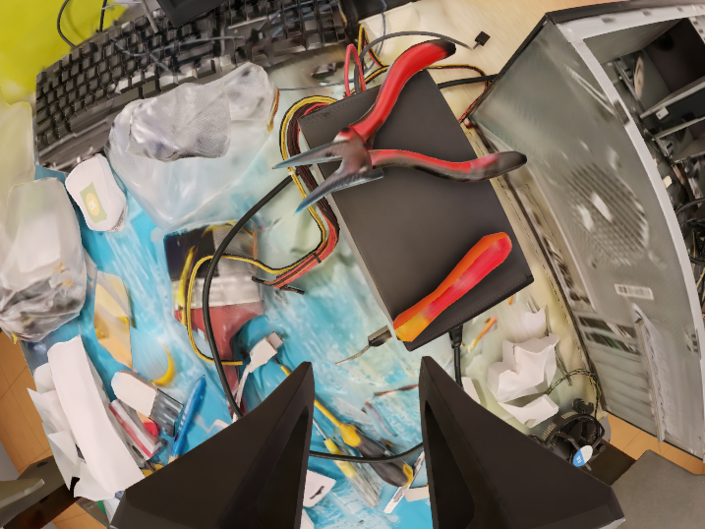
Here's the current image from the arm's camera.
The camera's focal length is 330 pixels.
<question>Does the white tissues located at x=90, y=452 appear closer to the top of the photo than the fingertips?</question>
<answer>No.</answer>
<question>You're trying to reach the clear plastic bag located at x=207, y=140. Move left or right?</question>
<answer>Left.</answer>
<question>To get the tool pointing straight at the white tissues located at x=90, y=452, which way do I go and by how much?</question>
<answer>35.2 cm to the left, then 25.1 cm down.</answer>
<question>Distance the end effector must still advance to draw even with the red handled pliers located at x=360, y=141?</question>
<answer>10.2 cm.</answer>
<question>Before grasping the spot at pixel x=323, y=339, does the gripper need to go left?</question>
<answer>Yes.</answer>
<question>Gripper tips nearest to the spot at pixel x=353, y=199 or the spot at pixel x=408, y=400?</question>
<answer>The spot at pixel x=353, y=199.</answer>
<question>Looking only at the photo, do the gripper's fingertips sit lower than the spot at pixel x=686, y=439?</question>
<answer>No.</answer>
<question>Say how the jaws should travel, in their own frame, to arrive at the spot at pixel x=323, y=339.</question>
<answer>4.9 cm to the left, then 13.3 cm down, then 17.8 cm forward.</answer>
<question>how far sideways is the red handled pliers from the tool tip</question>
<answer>0.4 cm to the left.</answer>
